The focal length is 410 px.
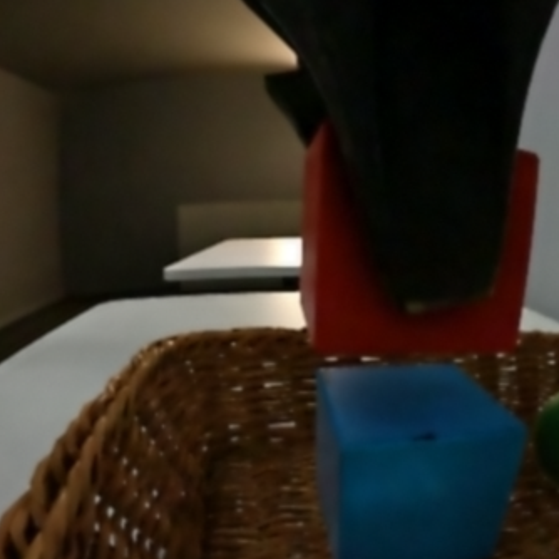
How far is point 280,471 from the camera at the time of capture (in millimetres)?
156

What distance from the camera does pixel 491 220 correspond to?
7.1 centimetres

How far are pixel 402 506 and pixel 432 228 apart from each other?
0.219 ft

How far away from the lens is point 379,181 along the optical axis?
2.70 inches

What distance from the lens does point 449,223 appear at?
7.1 centimetres

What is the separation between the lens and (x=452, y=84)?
0.067 m

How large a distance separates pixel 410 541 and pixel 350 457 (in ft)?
0.114

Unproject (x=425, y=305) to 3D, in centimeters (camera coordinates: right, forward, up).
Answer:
(2.8, 7.5, -0.5)

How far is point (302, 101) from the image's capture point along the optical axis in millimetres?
123

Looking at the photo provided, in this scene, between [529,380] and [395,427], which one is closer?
[395,427]

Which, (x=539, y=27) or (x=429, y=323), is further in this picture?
(x=429, y=323)

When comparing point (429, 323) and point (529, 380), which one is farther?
point (529, 380)

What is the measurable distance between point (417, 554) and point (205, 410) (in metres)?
0.114

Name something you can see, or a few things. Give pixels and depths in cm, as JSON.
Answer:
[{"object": "blue block", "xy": [454, 471], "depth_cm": 8.4}]

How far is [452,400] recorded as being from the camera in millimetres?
102

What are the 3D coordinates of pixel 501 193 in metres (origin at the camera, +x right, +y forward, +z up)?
(0.041, 0.069, 0.018)

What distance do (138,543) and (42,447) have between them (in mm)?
161

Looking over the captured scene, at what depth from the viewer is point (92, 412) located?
11.2cm
